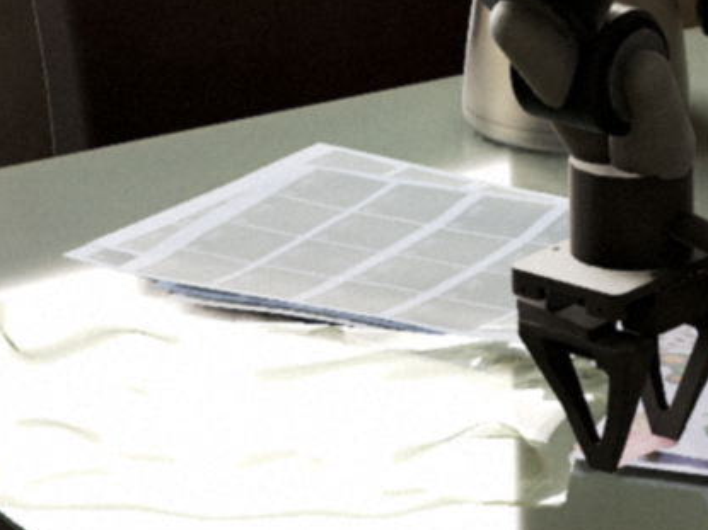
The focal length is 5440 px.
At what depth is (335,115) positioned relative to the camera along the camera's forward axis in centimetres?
323.8

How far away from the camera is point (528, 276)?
246.6 centimetres

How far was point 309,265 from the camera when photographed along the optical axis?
2.976 m

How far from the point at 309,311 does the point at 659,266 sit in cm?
47.3

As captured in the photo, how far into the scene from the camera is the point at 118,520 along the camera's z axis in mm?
2666

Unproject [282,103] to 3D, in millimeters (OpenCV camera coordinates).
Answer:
(-46, -104, 3479)

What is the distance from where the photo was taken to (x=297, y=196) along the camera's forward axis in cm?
307.9

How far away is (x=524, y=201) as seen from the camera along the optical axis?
3.052 metres

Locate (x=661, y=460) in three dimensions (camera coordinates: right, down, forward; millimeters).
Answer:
(153, 98, 2709)

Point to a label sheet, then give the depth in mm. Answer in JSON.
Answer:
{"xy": [352, 261], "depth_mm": 2979}

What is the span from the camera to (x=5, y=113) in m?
3.556

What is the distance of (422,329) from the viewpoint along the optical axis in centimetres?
287.3

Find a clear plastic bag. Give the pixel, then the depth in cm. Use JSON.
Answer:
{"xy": [371, 435], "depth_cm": 274.9}
